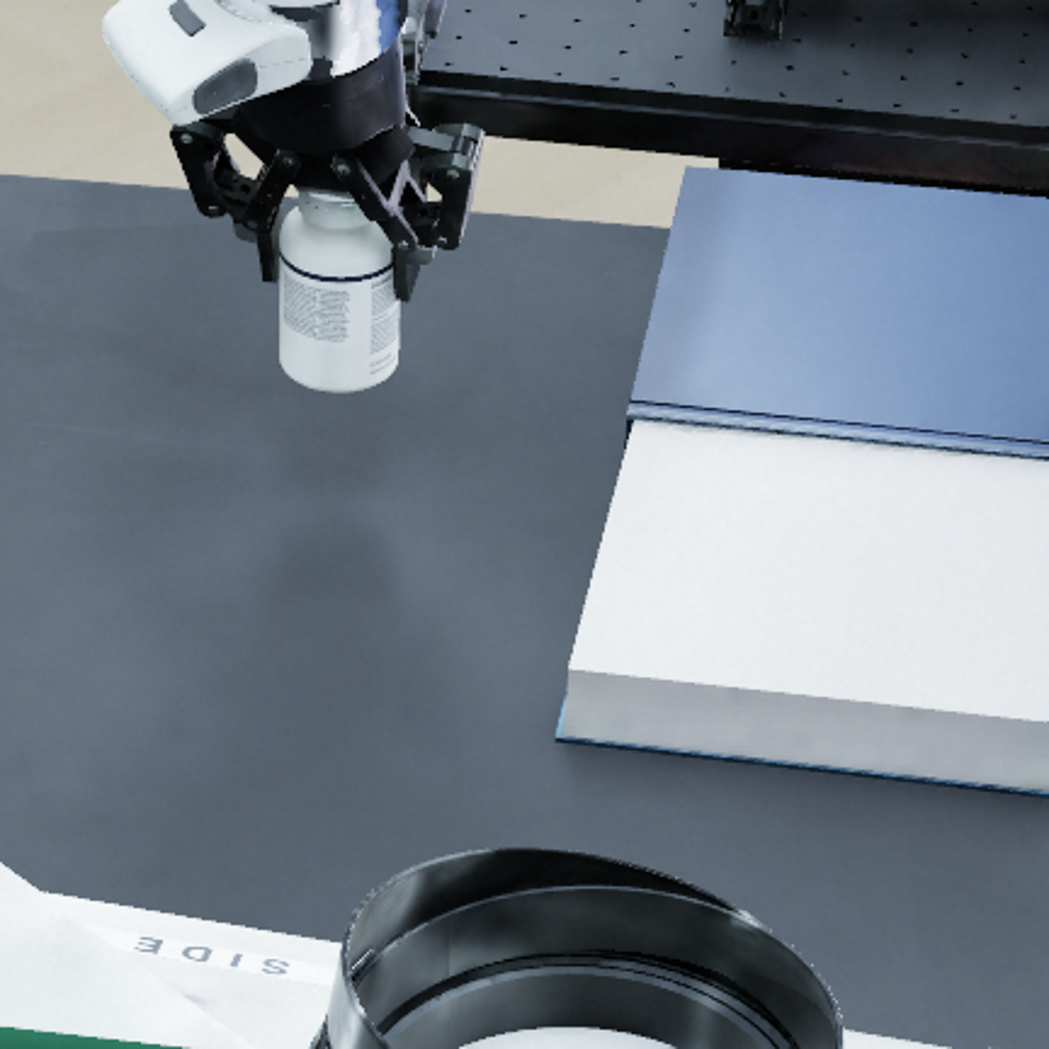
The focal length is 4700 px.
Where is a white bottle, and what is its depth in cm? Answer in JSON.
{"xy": [316, 338], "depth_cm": 217.7}
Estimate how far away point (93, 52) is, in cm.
416.1
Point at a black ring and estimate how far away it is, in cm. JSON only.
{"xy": [632, 957], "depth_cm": 180.2}
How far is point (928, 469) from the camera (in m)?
2.198
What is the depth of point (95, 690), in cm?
214.7
